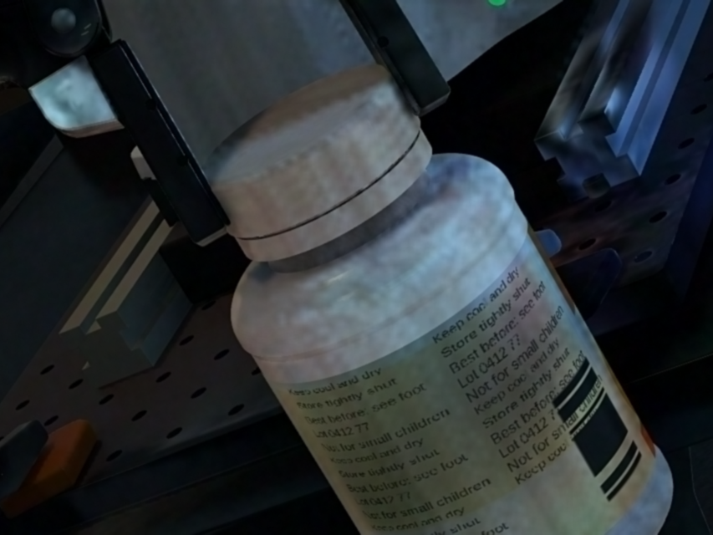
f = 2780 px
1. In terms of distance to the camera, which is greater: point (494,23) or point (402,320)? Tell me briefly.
Point (494,23) lies farther out.
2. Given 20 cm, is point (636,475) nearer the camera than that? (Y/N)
N
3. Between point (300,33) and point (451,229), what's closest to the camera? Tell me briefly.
Point (451,229).
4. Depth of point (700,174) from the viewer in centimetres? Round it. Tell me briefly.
Its depth is about 88 cm.
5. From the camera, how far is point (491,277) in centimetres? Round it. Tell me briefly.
Estimated at 47 cm.
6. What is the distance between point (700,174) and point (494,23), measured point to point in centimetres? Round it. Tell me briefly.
Looks like 11 cm.
